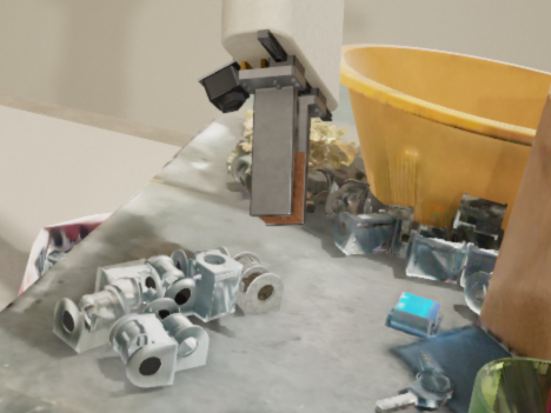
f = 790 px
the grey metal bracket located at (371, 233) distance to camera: 26.7 in
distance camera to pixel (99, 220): 39.9 in
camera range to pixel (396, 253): 27.2 in
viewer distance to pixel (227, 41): 18.7 in
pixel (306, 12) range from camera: 19.7 in
